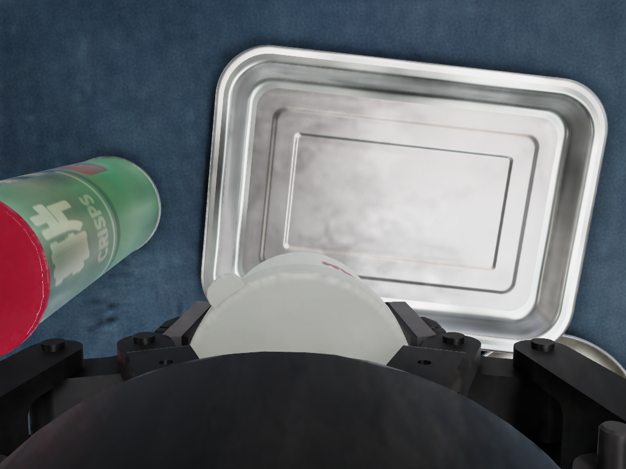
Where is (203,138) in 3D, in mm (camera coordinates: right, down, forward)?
(-73, -64, 448)

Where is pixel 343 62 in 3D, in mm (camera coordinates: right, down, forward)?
(19, -109, 419)

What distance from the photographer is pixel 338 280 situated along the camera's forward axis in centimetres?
14.8

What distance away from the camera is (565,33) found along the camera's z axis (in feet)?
1.423

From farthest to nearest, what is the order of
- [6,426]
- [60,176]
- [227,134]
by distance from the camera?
[227,134] → [60,176] → [6,426]

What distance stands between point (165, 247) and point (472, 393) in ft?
1.141

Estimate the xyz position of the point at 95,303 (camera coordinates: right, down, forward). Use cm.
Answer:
(-15.4, 4.9, 46.9)

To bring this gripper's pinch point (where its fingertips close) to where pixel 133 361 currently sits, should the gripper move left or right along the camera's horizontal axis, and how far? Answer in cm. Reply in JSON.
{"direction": "left", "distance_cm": 2.9}

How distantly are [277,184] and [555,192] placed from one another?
18.8 cm

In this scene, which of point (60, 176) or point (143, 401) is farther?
point (60, 176)

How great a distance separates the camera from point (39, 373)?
0.128 meters

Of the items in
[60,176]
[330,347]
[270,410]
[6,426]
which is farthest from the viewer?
[60,176]

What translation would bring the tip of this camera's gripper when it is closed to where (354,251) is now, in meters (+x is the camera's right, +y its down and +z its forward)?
(0.032, -0.018, 0.269)

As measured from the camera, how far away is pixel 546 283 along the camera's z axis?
0.459 metres

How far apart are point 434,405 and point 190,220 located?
1.356ft

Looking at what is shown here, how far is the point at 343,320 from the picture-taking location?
14.9 centimetres

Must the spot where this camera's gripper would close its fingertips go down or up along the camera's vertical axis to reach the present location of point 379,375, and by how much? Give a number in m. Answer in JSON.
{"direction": "up", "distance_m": 0.017}

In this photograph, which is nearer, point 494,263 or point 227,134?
point 227,134

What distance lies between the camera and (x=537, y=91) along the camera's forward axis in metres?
0.422

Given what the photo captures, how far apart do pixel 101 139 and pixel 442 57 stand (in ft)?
0.767

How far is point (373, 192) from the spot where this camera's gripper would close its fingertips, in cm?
27.2

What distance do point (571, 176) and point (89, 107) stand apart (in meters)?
0.324

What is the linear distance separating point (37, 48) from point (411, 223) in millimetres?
275

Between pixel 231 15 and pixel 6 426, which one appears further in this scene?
pixel 231 15

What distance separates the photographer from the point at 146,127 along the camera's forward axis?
1.465 ft

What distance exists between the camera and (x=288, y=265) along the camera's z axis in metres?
0.155

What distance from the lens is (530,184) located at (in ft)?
1.476
